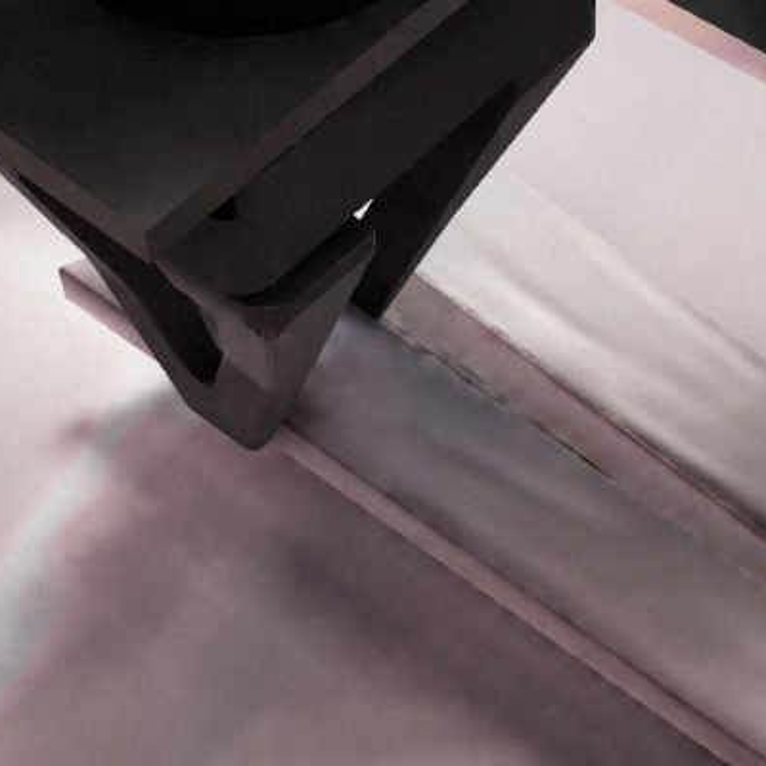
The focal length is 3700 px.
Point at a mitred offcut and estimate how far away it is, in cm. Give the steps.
Pixel: (602, 604)
Opposite edges: (586, 663), (679, 524)
Span in the image = √((679 − 586)² + (663 − 524)²) = 167 px
True span ≈ 2.4 cm
Depth = focal length × true span / span in the image = 3700 × 2.4 / 167 = 53.2 cm
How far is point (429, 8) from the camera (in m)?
0.457
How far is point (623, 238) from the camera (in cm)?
60.2
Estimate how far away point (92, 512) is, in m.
0.563
